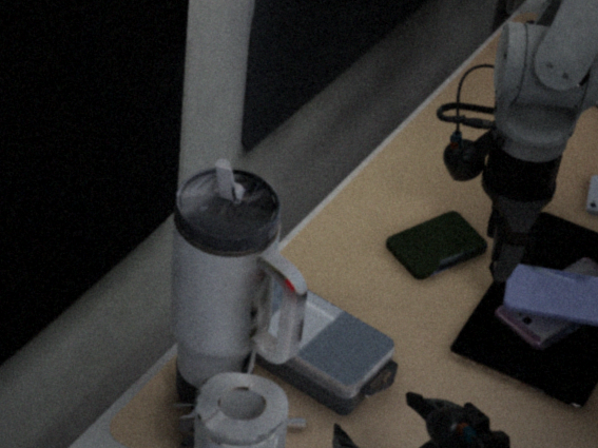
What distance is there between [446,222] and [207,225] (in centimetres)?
46.0

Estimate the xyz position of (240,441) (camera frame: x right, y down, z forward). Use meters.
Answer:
(-0.054, 0.202, 2.140)

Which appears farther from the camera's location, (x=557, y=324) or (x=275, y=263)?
(x=557, y=324)

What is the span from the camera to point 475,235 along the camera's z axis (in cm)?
249.2

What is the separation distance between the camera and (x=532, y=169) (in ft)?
7.521

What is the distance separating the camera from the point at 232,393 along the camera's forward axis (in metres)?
2.188

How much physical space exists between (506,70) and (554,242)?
1.130 ft

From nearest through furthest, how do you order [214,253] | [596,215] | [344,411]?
[214,253] → [344,411] → [596,215]

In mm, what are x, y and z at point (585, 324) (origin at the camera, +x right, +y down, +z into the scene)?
(299, 104, 2400)

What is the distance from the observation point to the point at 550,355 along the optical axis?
237.8 centimetres

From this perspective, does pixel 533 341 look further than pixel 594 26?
Yes

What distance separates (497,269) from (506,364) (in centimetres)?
9.9

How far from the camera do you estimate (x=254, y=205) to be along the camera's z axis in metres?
2.137

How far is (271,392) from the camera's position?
2.182 metres

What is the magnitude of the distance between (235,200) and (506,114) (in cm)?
30.3

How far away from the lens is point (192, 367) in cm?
224.4

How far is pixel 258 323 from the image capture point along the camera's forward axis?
2.198 meters
